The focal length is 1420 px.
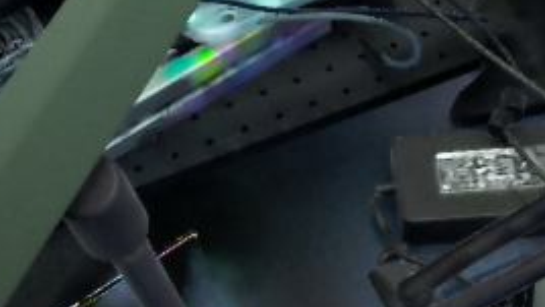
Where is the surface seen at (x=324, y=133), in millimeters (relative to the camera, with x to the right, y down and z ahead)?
(35, -14, 960)

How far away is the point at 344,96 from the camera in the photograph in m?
0.966

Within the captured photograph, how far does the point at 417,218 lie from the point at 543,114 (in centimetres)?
14.7

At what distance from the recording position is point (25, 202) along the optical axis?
0.464 m

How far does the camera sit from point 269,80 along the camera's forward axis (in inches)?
38.58

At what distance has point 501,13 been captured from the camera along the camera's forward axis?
100.9cm

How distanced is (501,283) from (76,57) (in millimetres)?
297

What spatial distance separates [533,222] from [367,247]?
150mm

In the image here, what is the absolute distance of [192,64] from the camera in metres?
0.936

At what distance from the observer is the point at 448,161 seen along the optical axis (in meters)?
0.901

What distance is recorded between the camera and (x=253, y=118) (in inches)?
37.63

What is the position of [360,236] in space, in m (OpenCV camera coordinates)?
(0.056, 0.052, 0.898)

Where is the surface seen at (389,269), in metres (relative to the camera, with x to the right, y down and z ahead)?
(0.071, 0.071, 0.868)

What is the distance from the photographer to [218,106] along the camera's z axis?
3.167 feet

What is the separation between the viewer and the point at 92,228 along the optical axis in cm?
49.4
